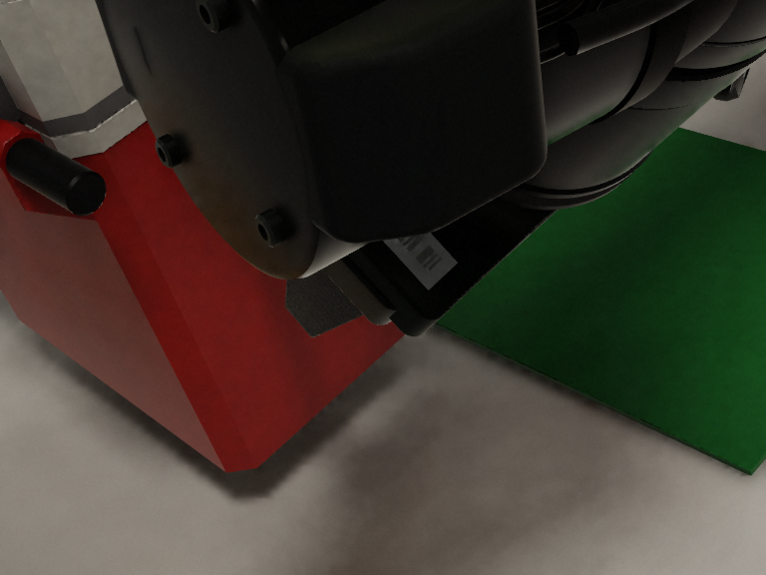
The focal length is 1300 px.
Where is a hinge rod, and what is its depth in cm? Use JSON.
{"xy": [74, 189], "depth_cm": 32.8}
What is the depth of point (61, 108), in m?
0.35
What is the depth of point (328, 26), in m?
0.14
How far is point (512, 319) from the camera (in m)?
0.51
